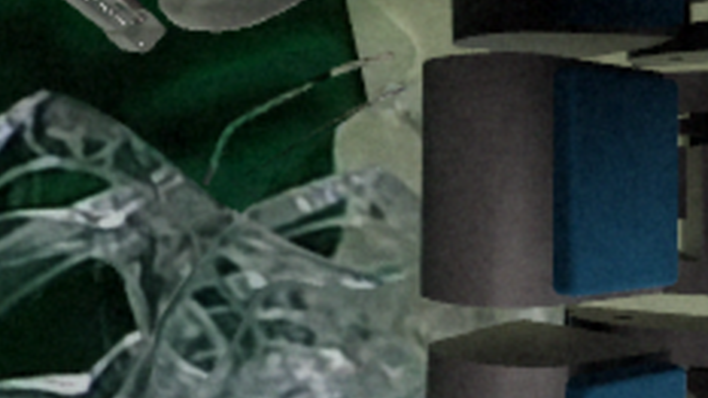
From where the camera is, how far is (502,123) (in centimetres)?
7.8

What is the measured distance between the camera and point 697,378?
0.101 meters

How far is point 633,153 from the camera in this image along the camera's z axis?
84 mm

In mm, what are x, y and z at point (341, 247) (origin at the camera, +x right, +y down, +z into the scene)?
(-3, 10, 172)

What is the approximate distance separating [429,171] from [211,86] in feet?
0.412

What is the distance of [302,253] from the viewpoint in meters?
0.163

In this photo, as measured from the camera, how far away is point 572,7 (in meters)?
0.097

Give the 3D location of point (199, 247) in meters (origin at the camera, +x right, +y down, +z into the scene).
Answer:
(-0.030, 0.009, 0.151)

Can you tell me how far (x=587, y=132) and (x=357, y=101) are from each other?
0.479ft

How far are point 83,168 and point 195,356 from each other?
42 mm

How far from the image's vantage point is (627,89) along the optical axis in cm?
8.3

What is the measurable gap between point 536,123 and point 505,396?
0.025m

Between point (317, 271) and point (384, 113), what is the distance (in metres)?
0.043

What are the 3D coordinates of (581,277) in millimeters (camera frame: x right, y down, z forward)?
(21, 7, 79)

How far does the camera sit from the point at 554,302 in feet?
0.264

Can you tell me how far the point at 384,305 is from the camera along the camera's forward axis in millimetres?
177

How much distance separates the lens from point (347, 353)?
16.5 cm
